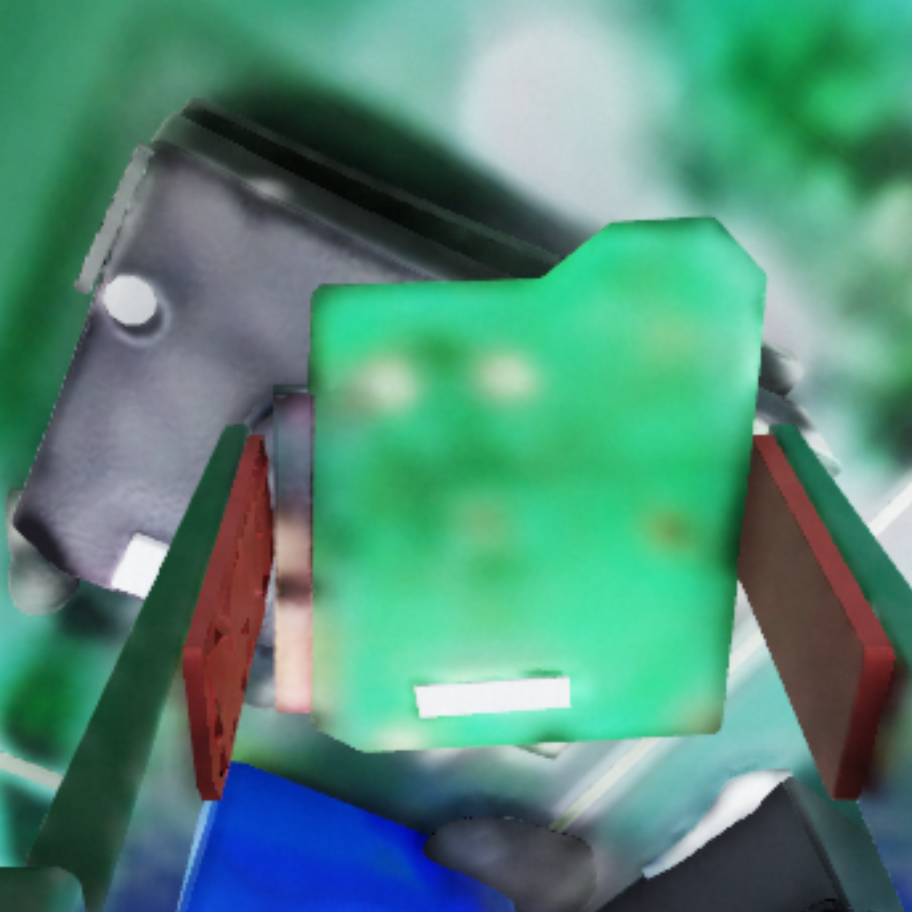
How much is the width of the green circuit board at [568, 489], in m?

0.064 m.

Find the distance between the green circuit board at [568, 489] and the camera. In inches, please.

5.5 in.

